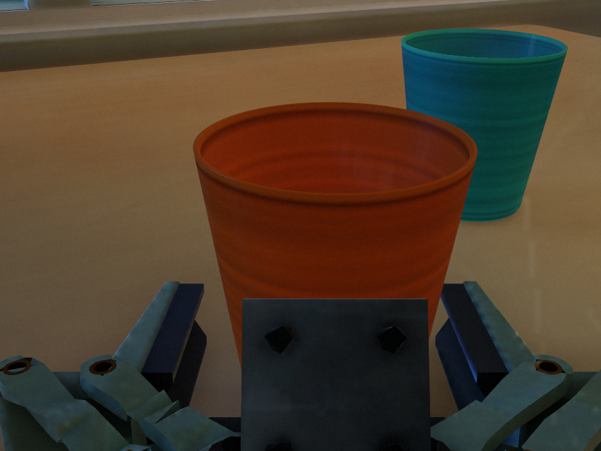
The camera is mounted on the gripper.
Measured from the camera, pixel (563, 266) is 0.285 meters away.
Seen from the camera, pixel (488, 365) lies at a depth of 0.162 meters.
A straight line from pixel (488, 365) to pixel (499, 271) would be 0.126 meters long.
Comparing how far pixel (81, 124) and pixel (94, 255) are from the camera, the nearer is pixel (94, 255).
